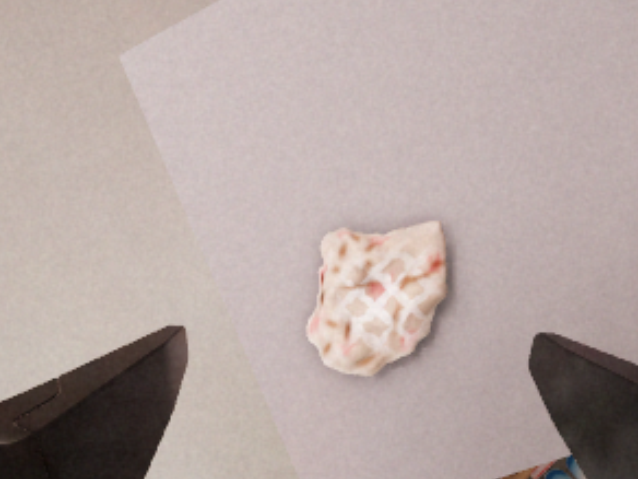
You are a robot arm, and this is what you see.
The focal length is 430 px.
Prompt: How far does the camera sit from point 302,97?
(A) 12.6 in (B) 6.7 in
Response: (A) 12.6 in

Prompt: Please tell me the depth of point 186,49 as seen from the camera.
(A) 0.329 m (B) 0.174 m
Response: (A) 0.329 m

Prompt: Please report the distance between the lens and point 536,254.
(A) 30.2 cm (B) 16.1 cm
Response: (A) 30.2 cm

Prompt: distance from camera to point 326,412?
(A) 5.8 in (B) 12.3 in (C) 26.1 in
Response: (B) 12.3 in

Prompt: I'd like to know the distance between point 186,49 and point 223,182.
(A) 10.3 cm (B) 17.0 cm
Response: (A) 10.3 cm

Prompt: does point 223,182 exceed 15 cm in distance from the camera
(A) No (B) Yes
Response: (B) Yes

